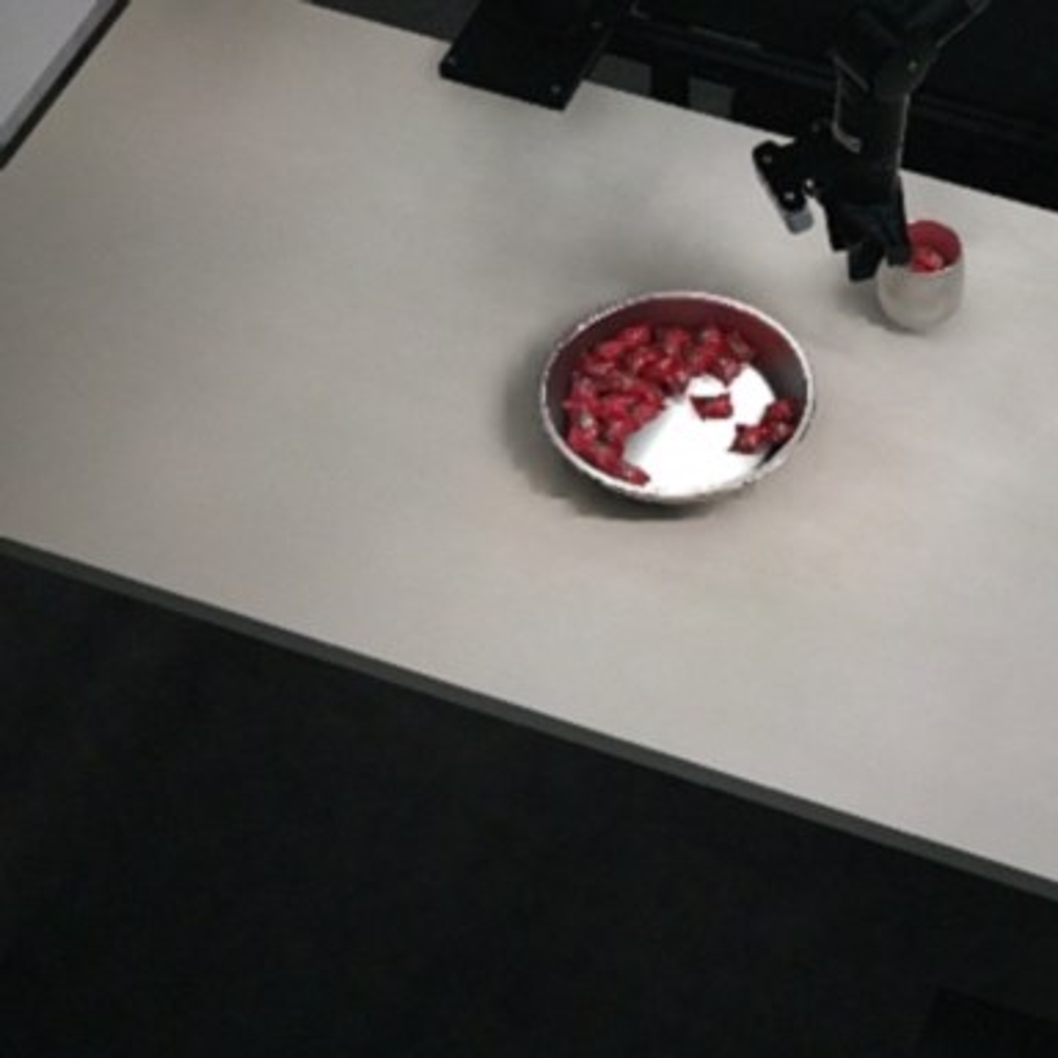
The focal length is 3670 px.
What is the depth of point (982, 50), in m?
3.42
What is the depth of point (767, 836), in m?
3.73
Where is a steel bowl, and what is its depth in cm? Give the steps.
Pixel: (687, 442)
Opposite edges: (537, 396), (814, 396)
Span in pixels = 814 - 537 = 277 px
Actual span ≈ 23.0 cm
Depth = focal length × actual span / span in pixels = 3670 × 23.0 / 277 = 304.7 cm
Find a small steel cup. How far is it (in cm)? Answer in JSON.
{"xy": [932, 304], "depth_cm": 311.9}
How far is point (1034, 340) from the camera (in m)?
3.15
